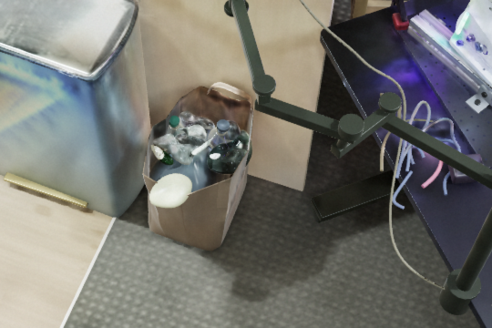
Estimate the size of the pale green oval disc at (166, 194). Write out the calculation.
Actual span ≈ 9.9 cm
Opposite edges: (156, 205), (185, 176)
Span in the image = √((185 − 156)² + (205 − 176)²) = 41 px
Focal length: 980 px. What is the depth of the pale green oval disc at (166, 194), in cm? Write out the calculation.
Depth = focal length × actual span ÷ span in the image = 980 × 9.9 ÷ 41 = 236.6 cm
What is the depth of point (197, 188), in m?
2.52
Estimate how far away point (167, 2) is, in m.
2.28
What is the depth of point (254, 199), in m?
2.77
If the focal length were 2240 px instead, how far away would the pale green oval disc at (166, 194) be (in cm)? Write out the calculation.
Depth = focal length × actual span ÷ span in the image = 2240 × 9.9 ÷ 41 = 540.9 cm
